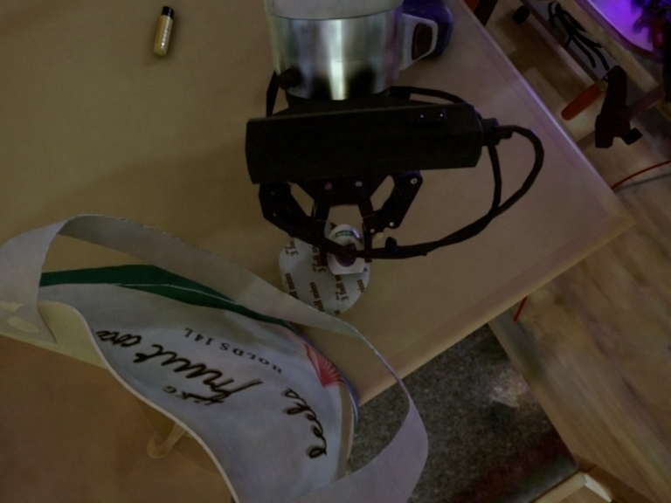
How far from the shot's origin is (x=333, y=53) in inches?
9.13

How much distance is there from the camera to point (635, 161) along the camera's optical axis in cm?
131.2

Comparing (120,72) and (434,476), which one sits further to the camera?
(434,476)

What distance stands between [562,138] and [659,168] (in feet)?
3.632

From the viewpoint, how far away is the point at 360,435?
0.773 metres

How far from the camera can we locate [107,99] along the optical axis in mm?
551

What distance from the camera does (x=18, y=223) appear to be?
0.526 m

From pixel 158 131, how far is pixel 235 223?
17.3 centimetres

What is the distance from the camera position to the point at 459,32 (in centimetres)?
55.3

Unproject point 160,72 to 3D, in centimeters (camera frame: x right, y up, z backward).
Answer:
(-24.8, 25.4, -55.5)

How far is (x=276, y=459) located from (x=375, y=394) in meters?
0.309

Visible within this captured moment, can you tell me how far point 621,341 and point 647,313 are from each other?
12.7 cm

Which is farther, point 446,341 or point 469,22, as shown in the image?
point 469,22

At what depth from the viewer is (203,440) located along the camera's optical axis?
154 millimetres

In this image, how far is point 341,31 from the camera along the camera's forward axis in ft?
0.734

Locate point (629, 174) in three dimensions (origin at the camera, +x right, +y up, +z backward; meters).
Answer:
(0.978, 0.257, -1.305)

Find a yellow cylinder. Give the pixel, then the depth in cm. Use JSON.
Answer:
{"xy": [165, 20], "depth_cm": 55.0}

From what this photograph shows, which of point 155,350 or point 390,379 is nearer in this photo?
point 155,350
